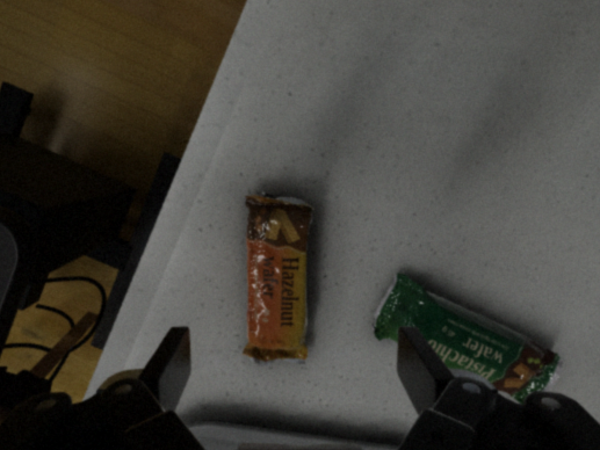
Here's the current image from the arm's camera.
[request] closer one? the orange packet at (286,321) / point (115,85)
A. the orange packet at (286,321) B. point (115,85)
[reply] A
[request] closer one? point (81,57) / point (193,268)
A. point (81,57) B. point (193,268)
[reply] B
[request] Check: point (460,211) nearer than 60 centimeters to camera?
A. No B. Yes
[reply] B
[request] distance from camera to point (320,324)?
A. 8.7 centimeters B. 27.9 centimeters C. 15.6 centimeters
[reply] B
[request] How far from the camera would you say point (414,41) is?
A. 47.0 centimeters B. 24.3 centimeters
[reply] B
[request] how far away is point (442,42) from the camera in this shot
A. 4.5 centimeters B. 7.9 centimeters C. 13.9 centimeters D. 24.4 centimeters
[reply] D
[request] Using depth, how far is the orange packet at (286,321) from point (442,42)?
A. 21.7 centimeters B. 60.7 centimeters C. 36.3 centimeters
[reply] A
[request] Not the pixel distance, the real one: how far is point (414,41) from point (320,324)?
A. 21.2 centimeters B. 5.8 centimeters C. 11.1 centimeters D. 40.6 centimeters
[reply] A
